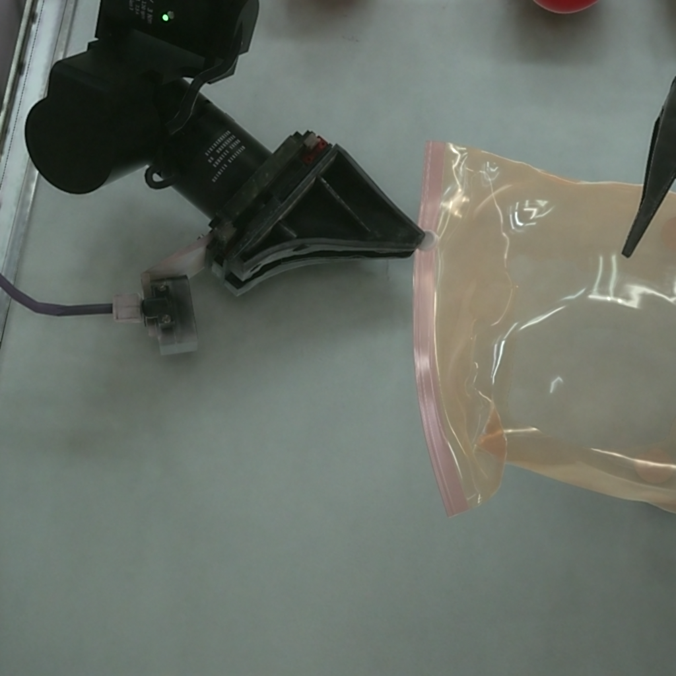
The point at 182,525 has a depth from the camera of 62.1 centimeters.
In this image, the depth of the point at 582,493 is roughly 62.5 centimeters.
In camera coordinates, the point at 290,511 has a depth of 62.4 centimeters.
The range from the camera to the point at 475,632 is 59.6 centimeters.
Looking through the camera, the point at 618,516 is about 62.0 centimeters away.
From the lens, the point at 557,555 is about 61.2 centimeters away.
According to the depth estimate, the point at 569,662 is 58.9 centimeters from the camera.
